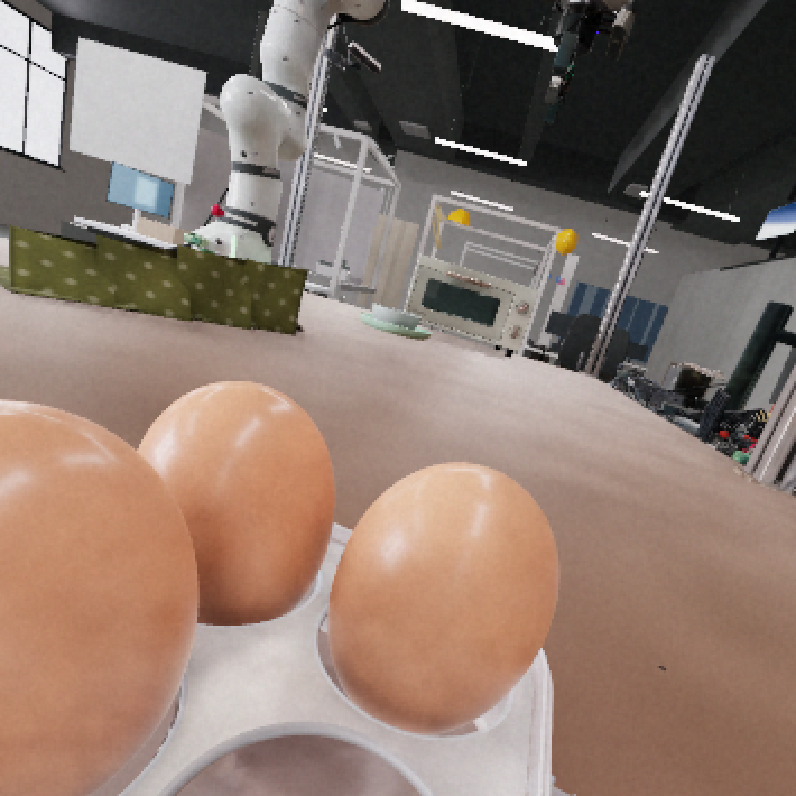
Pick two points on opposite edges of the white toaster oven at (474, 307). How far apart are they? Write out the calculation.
Actual span ≈ 35.6 cm
Endpoints: (410, 286), (526, 325)
Span in pixels = sqrt((526 - 410)^2 + (325 - 286)^2) = 122 px
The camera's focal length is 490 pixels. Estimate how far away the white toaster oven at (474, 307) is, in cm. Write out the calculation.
Distance from the camera = focal length * actual span / span in pixels = 490 * 35.6 / 122 = 143.0 cm
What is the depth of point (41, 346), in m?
0.319
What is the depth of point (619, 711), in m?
0.145
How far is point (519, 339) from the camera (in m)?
1.438
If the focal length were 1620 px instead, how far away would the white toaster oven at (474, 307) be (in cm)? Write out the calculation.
Distance from the camera = focal length * actual span / span in pixels = 1620 * 35.6 / 122 = 472.7 cm
